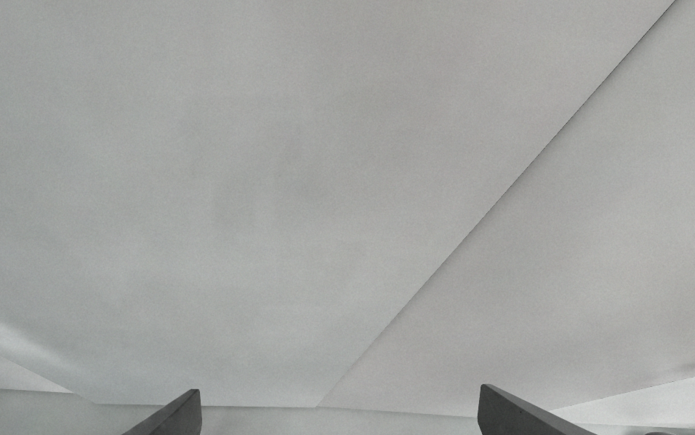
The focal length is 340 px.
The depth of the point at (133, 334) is 300 mm.
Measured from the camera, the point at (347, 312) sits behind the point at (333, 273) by 55 mm.
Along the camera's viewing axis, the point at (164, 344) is 327 mm out.
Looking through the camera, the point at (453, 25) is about 108 mm away.
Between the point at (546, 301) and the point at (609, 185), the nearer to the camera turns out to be the point at (609, 185).
